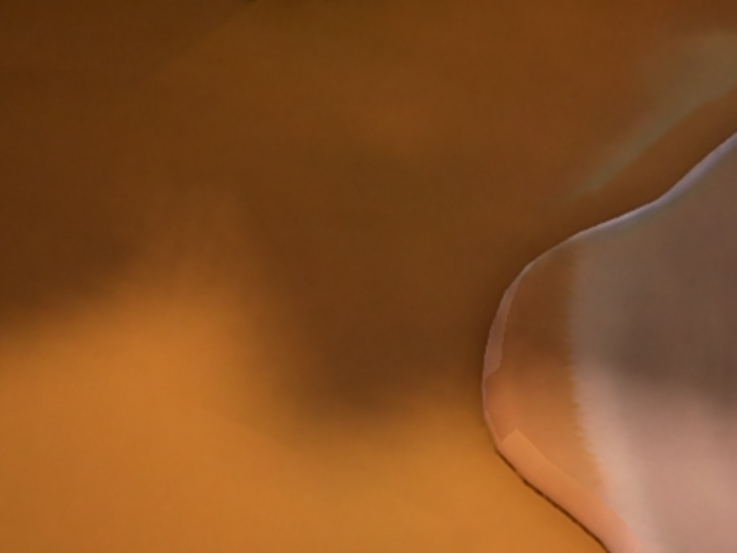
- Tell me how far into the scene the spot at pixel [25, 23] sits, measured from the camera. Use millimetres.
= 531
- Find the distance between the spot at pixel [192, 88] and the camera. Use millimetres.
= 523
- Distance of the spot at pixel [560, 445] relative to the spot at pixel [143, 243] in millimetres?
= 50
